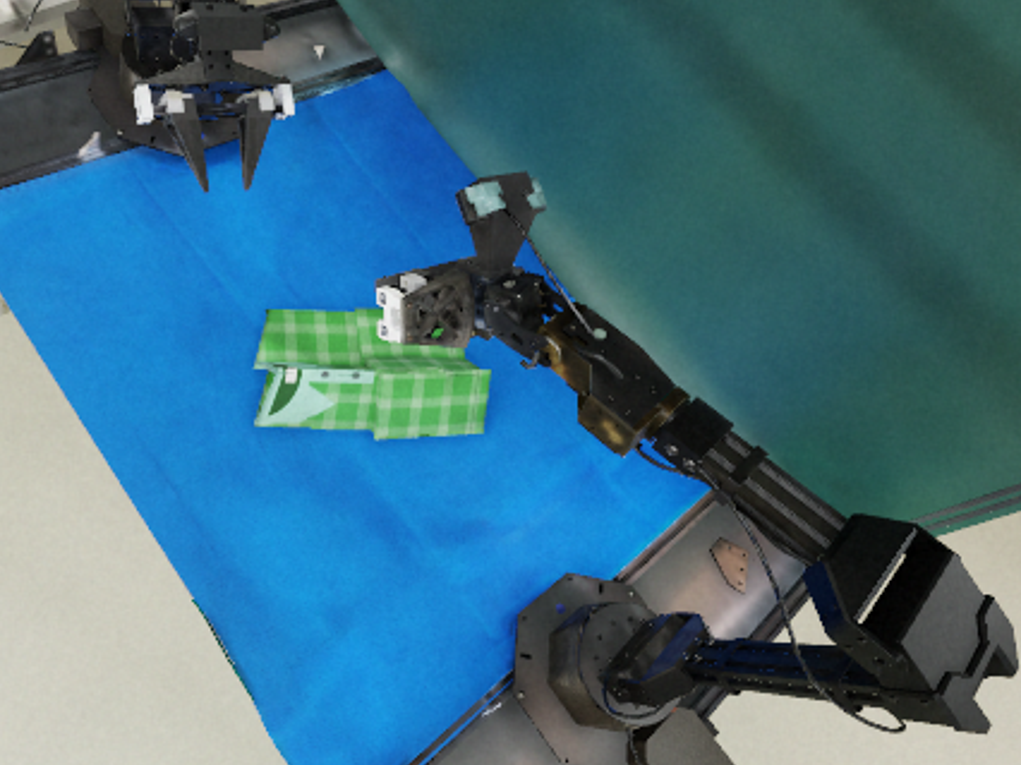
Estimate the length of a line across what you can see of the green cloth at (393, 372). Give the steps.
True size ≈ 27.6 cm
Opposite edges: (268, 372), (491, 372)
Size in pixels = 491 − 268 = 223 px
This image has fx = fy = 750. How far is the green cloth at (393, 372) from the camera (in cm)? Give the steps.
Distance = focal length × true size / size in pixels = 750 × 27.6 / 223 = 92.8 cm
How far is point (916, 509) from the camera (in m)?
0.91
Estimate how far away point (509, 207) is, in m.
0.60
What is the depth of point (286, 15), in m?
1.21
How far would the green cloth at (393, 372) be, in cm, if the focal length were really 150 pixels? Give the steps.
Distance = focal length × true size / size in pixels = 150 × 27.6 / 223 = 18.6 cm
